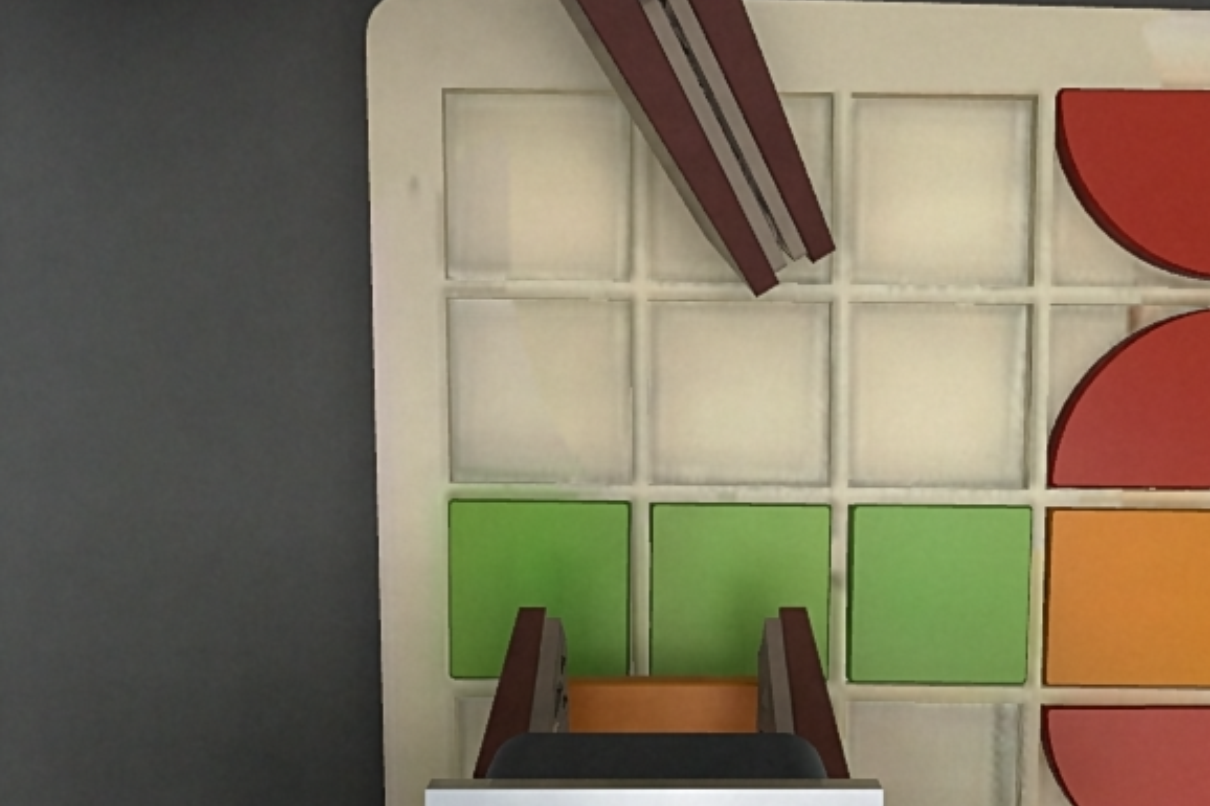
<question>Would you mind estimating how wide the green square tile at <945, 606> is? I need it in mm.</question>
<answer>I'd say 26 millimeters.</answer>
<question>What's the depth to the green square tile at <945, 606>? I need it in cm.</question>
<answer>Approximately 19.1 centimeters.</answer>
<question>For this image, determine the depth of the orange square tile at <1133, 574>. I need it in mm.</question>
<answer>Roughly 190 millimeters from the viewpoint.</answer>
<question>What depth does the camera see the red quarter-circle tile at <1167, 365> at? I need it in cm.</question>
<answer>It's about 18.8 centimeters away.</answer>
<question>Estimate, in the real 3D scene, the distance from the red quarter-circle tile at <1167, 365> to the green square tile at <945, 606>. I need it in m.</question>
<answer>0.046 meters or so.</answer>
